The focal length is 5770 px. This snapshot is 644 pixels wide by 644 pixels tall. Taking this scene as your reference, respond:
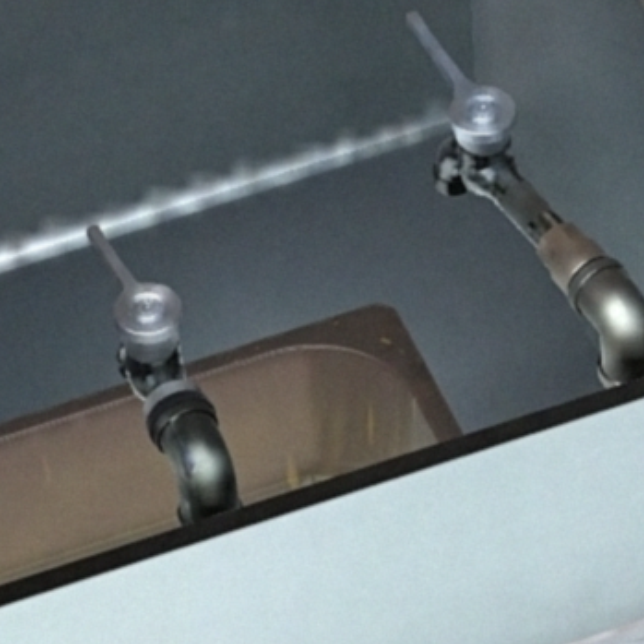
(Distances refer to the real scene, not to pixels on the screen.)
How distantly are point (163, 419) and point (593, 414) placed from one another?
0.185 metres

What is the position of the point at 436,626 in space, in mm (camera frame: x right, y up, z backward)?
(45, -119, -2254)

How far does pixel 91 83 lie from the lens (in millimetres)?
2972

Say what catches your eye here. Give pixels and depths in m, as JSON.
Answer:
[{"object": "long tap lever", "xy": [488, 126], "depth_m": 2.458}]

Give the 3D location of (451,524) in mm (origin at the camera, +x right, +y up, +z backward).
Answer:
(51, -81, -2289)

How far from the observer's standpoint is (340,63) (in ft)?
9.937

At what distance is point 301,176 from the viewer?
306.1 cm

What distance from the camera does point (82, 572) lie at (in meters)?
2.312

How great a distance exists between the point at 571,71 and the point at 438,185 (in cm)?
38.4

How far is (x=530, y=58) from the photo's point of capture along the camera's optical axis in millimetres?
2963

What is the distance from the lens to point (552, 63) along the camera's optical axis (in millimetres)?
2924

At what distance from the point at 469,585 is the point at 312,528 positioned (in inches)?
2.75

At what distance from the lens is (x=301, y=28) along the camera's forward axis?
9.844 ft

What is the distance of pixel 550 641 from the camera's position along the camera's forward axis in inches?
88.42
